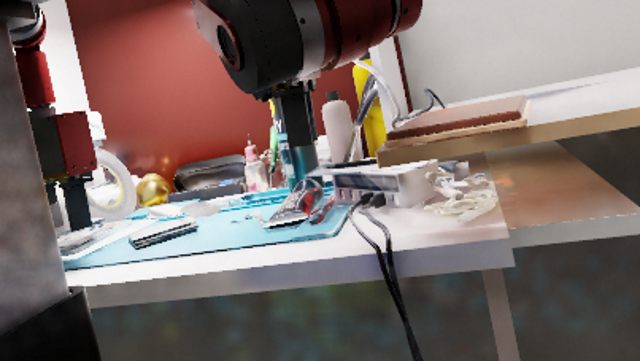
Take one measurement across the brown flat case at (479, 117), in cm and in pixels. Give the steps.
Real span ≈ 13.8 cm
Endpoints: (387, 132), (530, 109)
Span in the image = √((530 - 387)² + (132 - 109)²) = 145 px
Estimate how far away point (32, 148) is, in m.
0.417
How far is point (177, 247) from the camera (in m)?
0.660
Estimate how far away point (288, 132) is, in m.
0.617
